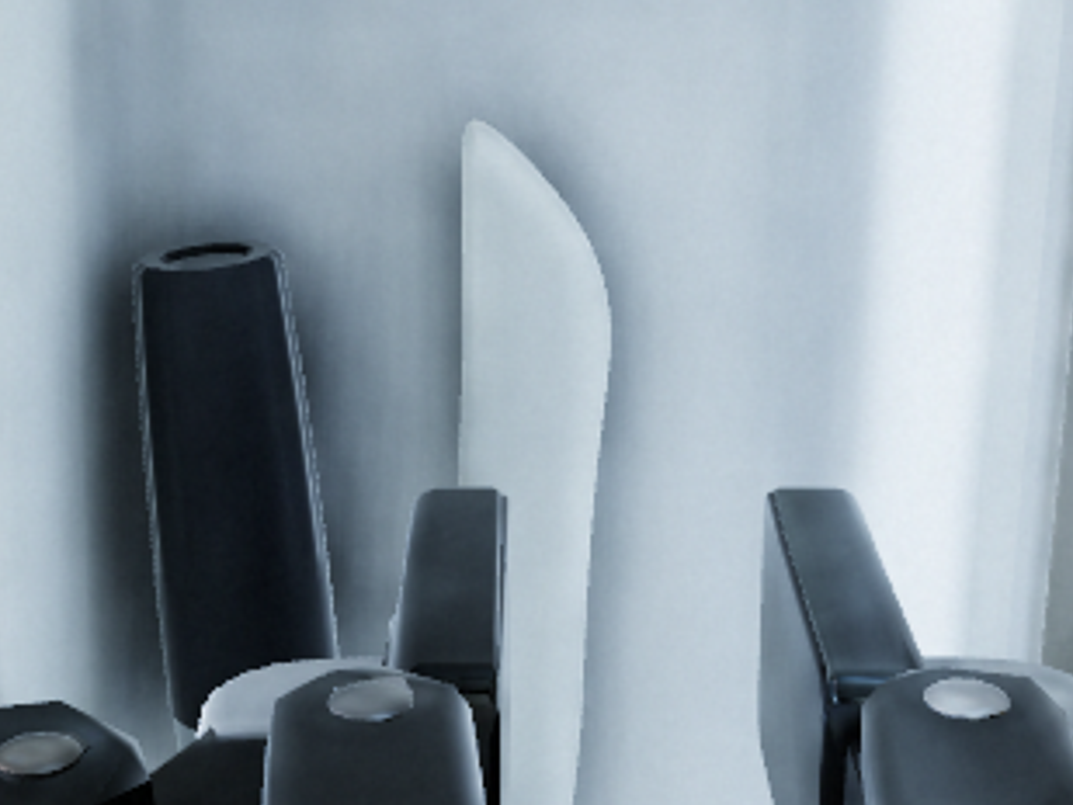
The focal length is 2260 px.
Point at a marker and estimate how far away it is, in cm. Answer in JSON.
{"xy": [217, 459], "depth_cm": 23.4}
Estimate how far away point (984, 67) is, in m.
0.199
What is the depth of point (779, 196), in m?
0.244
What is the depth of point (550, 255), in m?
0.238
